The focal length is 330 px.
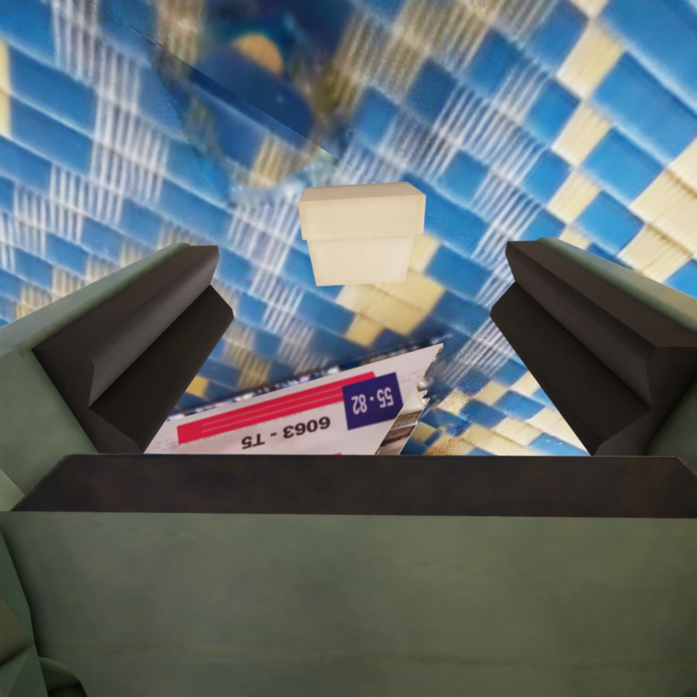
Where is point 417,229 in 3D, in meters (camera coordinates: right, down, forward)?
(0.027, -0.047, 0.128)

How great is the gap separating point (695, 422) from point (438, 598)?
49 millimetres

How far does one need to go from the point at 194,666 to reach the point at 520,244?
0.298 ft

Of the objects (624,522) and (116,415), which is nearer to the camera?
(624,522)

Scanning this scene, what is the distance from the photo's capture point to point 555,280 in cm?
6.3

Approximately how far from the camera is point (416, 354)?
197mm

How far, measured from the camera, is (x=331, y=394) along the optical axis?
0.671 ft

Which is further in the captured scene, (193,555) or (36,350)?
(36,350)

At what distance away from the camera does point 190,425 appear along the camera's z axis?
0.757 feet

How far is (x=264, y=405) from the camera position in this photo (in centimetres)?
21.7

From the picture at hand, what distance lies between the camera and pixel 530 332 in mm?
75

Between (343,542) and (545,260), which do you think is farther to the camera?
(545,260)

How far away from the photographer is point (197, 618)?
0.71 inches

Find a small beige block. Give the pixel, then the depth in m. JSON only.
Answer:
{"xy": [343, 251], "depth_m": 0.152}

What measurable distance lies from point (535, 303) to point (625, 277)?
0.79 inches

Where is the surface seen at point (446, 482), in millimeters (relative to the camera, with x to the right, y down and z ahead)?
(7, 10, 25)

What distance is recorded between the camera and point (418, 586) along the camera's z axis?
1.9 centimetres
